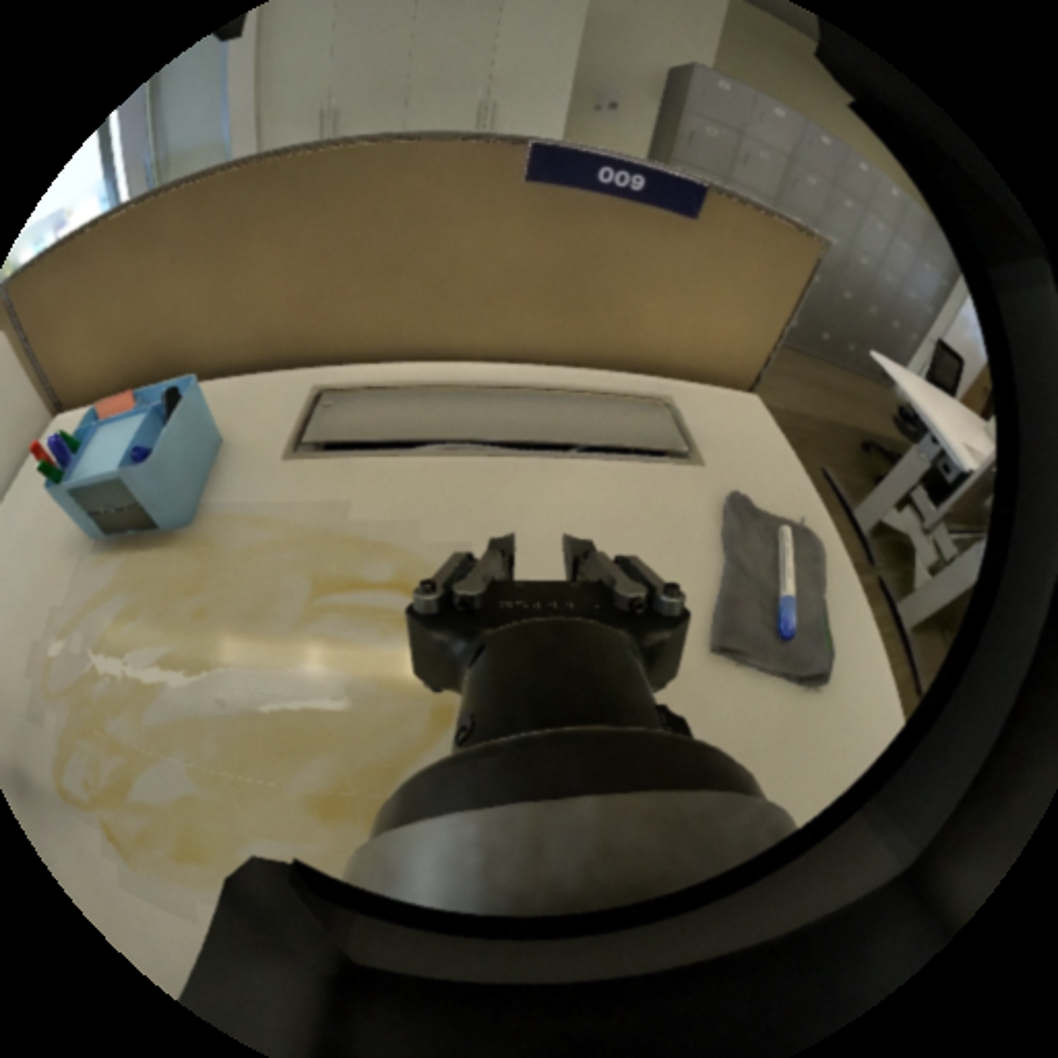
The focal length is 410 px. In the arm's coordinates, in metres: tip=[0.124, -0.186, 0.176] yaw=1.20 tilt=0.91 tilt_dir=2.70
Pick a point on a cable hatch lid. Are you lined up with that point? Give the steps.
Cable hatch lid: pixel (503, 422)
Where the gripper would land, going straight down: (518, 611)
Offset right in the image ~ -0.025 m
Offset up in the image ~ 0.229 m
Image right, in the arm's axes = (cos(yaw), sin(yaw)) = (cos(1.20), sin(1.20)) = (0.362, 0.932)
Image up, in the arm's axes = (-sin(yaw), cos(yaw)) = (-0.932, 0.362)
Move = offset right * image right + offset up * image up = -0.025 * (0.362, 0.932) + 0.229 * (-0.932, 0.362) = (-0.222, 0.060) m
Target = tip + move = (0.124, -0.186) + (-0.222, 0.060) = (-0.098, -0.126) m
Length of the move = sqrt((-0.222)**2 + 0.060**2) = 0.230 m
Lined up (within 0.02 m)? 0.230 >= 0.02, so no
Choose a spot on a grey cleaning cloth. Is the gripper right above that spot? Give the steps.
Grey cleaning cloth: pixel (747, 554)
Where the gripper would land, going straight down: (518, 611)
Offset right in the image ~ 0.239 m
Offset up in the image ~ 0.068 m
Image right, in the arm's axes = (cos(yaw), sin(yaw)) = (cos(1.20), sin(1.20)) = (0.362, 0.932)
Image up, in the arm's axes = (-sin(yaw), cos(yaw)) = (-0.932, 0.362)
Move = offset right * image right + offset up * image up = 0.239 * (0.362, 0.932) + 0.068 * (-0.932, 0.362) = (0.023, 0.247) m
Target = tip + move = (0.124, -0.186) + (0.023, 0.247) = (0.147, 0.061) m
Length of the move = sqrt(0.023**2 + 0.247**2) = 0.248 m
Lined up (within 0.02 m)? 0.248 >= 0.02, so no
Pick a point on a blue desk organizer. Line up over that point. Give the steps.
Blue desk organizer: pixel (104, 476)
Where the gripper would land, going straight down: (518, 611)
Offset right in the image ~ -0.415 m
Offset up in the image ~ 0.037 m
Image right, in the arm's axes = (cos(yaw), sin(yaw)) = (cos(1.20), sin(1.20)) = (0.362, 0.932)
Image up, in the arm's axes = (-sin(yaw), cos(yaw)) = (-0.932, 0.362)
Move = offset right * image right + offset up * image up = -0.415 * (0.362, 0.932) + 0.037 * (-0.932, 0.362) = (-0.185, -0.373) m
Target = tip + move = (0.124, -0.186) + (-0.185, -0.373) = (-0.061, -0.559) m
Length of the move = sqrt((-0.185)**2 + (-0.373)**2) = 0.416 m
Lined up already (within 0.02 m)? 0.416 >= 0.02, so no
